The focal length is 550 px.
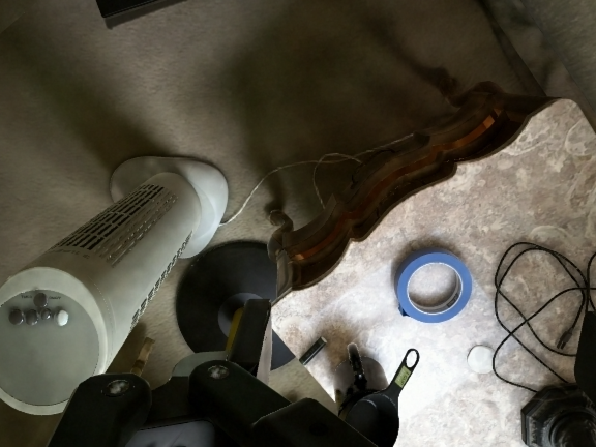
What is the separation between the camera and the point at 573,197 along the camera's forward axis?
2.580ft

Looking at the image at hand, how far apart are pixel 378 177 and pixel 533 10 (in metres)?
0.33

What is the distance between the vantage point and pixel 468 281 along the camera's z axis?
2.582 ft

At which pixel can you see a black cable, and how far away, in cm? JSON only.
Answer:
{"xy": [566, 336], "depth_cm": 83.3}

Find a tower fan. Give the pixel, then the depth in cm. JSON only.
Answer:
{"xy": [43, 326], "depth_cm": 63.3}

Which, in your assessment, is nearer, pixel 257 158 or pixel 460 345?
pixel 460 345

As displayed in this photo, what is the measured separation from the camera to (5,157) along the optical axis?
1.29 meters

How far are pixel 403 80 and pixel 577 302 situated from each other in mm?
657

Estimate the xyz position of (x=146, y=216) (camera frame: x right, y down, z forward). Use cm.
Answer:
(-25.2, -1.1, 91.9)

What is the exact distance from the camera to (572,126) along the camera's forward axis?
76.0cm

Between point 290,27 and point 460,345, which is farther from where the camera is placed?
point 290,27

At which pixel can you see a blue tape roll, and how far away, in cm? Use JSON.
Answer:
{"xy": [412, 309], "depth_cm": 79.6}

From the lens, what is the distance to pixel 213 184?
4.235ft

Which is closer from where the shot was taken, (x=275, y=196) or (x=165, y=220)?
(x=165, y=220)

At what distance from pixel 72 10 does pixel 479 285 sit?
40.28 inches

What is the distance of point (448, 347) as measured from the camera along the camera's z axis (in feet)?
2.77

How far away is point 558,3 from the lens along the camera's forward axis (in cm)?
65.5

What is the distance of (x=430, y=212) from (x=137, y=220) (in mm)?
452

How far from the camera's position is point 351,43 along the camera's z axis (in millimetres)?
1251

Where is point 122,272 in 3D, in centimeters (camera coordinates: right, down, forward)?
(-23.1, 6.5, 72.8)

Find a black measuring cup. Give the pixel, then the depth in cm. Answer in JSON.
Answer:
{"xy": [381, 424], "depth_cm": 77.2}
